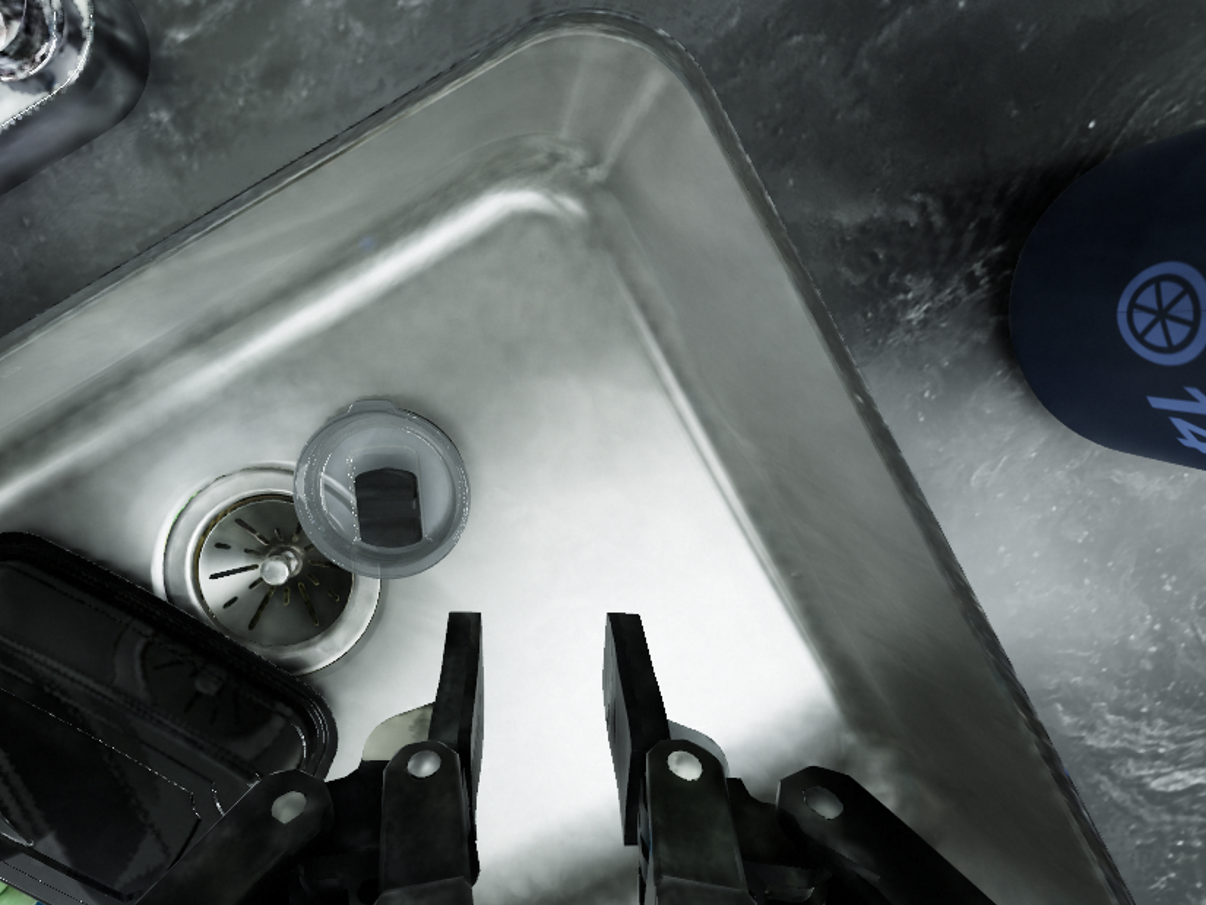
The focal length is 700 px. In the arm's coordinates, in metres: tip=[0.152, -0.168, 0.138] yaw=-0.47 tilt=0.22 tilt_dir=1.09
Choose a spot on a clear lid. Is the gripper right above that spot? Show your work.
Clear lid: pixel (399, 494)
Spot straight below the gripper: (527, 461)
Gap right in the picture ≈ -0.065 m
Gap up in the picture ≈ -0.015 m
Picture right, in the arm's axes = (cos(yaw), sin(yaw)) = (cos(-0.47), sin(-0.47)) = (0.892, -0.453)
Picture up, in the arm's axes = (-sin(yaw), cos(yaw)) = (0.453, 0.892)
Move = gap right × picture right + gap up × picture up = -0.065 × (0.892, -0.453) + (-0.015) × (0.453, 0.892) = (-0.065, 0.016) m
New position = tip + move = (0.152, -0.168) + (-0.065, 0.016) = (0.087, -0.152) m
Length of the move = √((-0.065)² + 0.016²) = 0.067 m
Lined up (within 0.02 m)? 0.067 ≥ 0.02, so no
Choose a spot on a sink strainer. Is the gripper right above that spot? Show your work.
Sink strainer: pixel (271, 591)
Spot straight below the gripper: (527, 461)
Gap right in the picture ≈ -0.146 m
Gap up in the picture ≈ -0.080 m
Picture right, in the arm's axes = (cos(yaw), sin(yaw)) = (cos(-0.47), sin(-0.47)) = (0.892, -0.453)
Picture up, in the arm's axes = (-sin(yaw), cos(yaw)) = (0.453, 0.892)
Move = gap right × picture right + gap up × picture up = -0.146 × (0.892, -0.453) + (-0.080) × (0.453, 0.892) = (-0.166, -0.005) m
New position = tip + move = (0.152, -0.168) + (-0.166, -0.005) = (-0.014, -0.173) m
Length of the move = √((-0.166)² + (-0.005)²) = 0.166 m
Lined up (within 0.02 m)? 0.166 ≥ 0.02, so no
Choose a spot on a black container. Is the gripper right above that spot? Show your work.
Black container: pixel (79, 712)
Spot straight below the gripper: (527, 461)
Gap right in the picture ≈ -0.208 m
Gap up in the picture ≈ -0.108 m
Picture right, in the arm's axes = (cos(yaw), sin(yaw)) = (cos(-0.47), sin(-0.47)) = (0.892, -0.453)
Picture up, in the arm's axes = (-sin(yaw), cos(yaw)) = (0.453, 0.892)
Move = gap right × picture right + gap up × picture up = -0.208 × (0.892, -0.453) + (-0.108) × (0.453, 0.892) = (-0.234, -0.002) m
New position = tip + move = (0.152, -0.168) + (-0.234, -0.002) = (-0.082, -0.170) m
Length of the move = √((-0.234)² + (-0.002)²) = 0.234 m
Lined up (within 0.02 m)? 0.234 ≥ 0.02, so no
